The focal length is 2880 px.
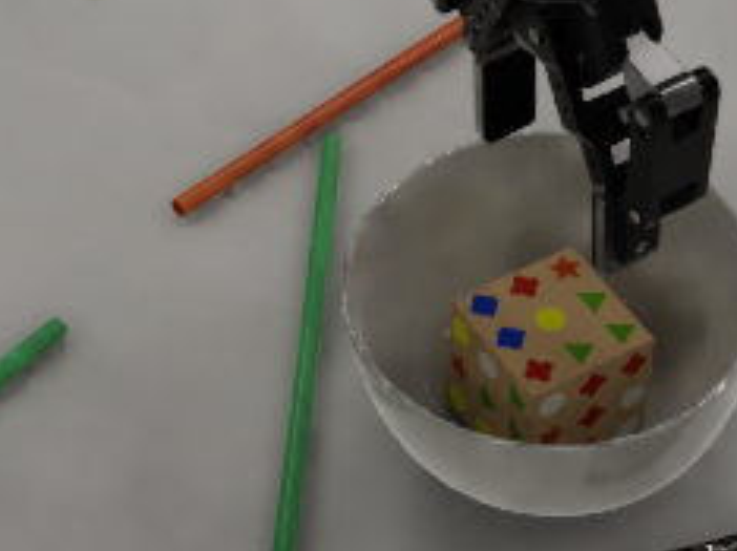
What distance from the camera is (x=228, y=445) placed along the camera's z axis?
1.079m

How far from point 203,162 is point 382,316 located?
0.150 metres

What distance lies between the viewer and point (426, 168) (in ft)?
3.478

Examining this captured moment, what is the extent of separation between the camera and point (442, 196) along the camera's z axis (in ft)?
3.514

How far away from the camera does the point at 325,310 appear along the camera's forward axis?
1124 millimetres

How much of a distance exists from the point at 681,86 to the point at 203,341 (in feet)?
0.959

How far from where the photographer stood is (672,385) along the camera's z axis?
1073mm

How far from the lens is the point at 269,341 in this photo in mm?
1114

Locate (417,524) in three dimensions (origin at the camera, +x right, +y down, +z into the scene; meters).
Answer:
(0.018, 0.091, 1.052)

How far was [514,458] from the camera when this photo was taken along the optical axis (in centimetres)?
97.5

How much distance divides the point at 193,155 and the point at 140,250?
0.056 metres

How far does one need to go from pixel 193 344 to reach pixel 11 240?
93mm

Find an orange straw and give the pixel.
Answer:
(193, 196)

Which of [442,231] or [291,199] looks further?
[291,199]

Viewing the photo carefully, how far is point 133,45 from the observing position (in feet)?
4.028

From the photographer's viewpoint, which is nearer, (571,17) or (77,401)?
(571,17)

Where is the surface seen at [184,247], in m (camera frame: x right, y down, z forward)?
(-0.073, -0.011, 1.148)

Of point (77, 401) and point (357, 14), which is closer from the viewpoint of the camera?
point (77, 401)
